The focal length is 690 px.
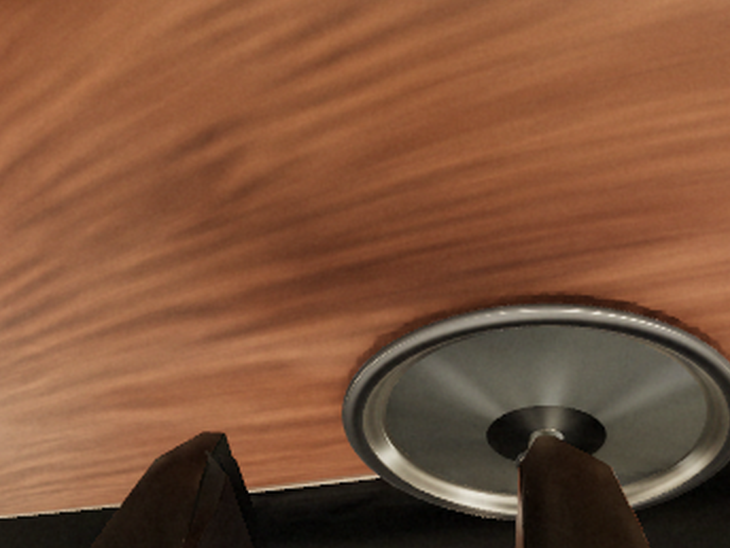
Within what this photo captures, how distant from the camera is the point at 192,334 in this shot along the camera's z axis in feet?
0.50

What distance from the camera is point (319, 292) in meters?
0.14

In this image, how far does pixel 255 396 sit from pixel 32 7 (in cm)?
10.5

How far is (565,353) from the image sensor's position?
0.444 feet

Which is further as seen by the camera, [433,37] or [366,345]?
[366,345]

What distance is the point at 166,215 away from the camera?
0.409ft

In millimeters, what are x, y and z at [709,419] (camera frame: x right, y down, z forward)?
(81, 33, 145)

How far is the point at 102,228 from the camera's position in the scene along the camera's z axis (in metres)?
0.13

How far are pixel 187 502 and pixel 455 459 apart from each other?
4.28 inches

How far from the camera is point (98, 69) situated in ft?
0.34

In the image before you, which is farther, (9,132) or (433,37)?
(9,132)

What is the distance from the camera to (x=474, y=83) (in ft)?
0.31

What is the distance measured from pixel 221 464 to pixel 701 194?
83mm

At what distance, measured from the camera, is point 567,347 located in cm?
13.4

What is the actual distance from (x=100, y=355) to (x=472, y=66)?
116mm

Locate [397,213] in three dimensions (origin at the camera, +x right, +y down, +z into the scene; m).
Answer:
(0.005, -0.010, 0.117)
